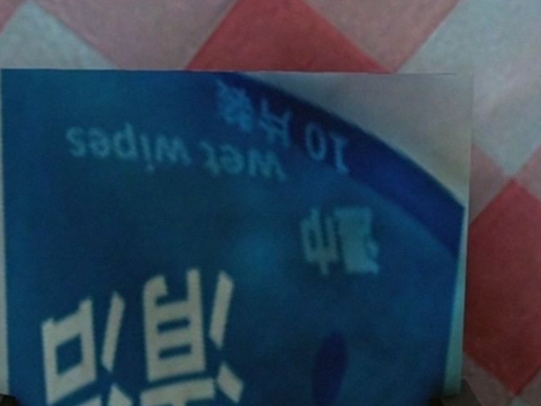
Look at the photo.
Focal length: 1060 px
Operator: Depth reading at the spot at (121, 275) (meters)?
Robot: 0.13 m
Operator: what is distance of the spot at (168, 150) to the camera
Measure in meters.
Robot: 0.13 m
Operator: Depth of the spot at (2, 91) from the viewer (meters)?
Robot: 0.13 m
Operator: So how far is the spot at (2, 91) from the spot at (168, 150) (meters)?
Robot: 0.02 m
